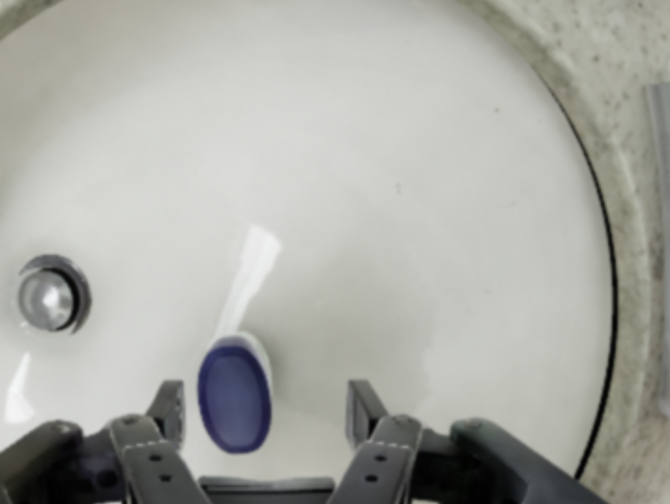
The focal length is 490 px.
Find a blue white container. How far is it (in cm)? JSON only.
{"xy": [244, 390], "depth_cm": 22.9}
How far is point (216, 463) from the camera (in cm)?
29.4
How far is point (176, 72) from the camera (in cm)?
22.3
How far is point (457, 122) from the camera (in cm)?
20.5
